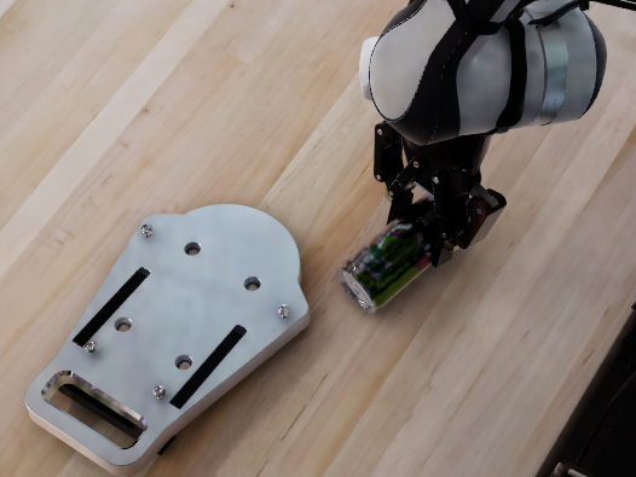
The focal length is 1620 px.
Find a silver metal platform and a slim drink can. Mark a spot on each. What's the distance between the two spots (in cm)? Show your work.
Silver metal platform: at (155, 318), depth ≈ 144.7 cm
Slim drink can: at (404, 263), depth ≈ 144.2 cm
Gap across the image ≈ 22.8 cm
Depth gap = 144.7 − 144.2 = 0.5 cm
Straight-line distance = √(gap across the image² + depth gap²) = √(22.8² + 0.5²) = 22.8 cm
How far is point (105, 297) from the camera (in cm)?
146.0
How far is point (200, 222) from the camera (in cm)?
150.9
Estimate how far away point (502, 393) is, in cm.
142.3
